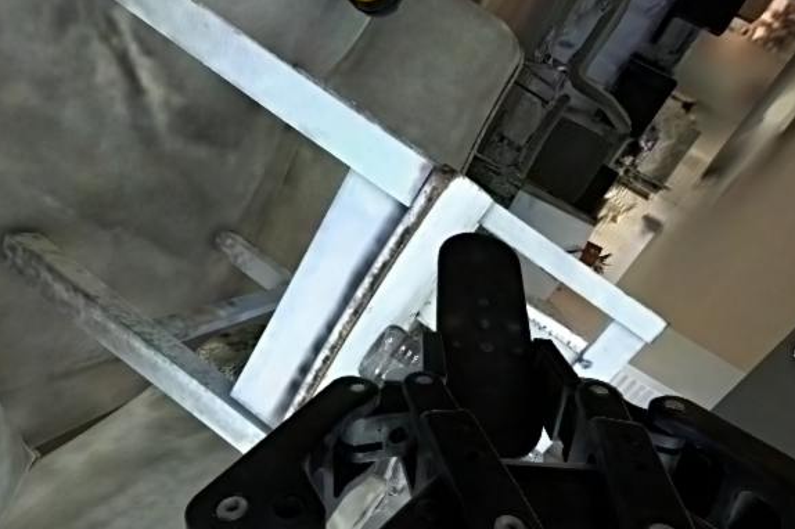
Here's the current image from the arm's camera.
| approach-axis distance from fingertips to the white chair near (363, 284) (inches) | 4.7 |
| lateral move to align with the white chair near (363, 284) (inches; use signs: + is right) | -2.3 |
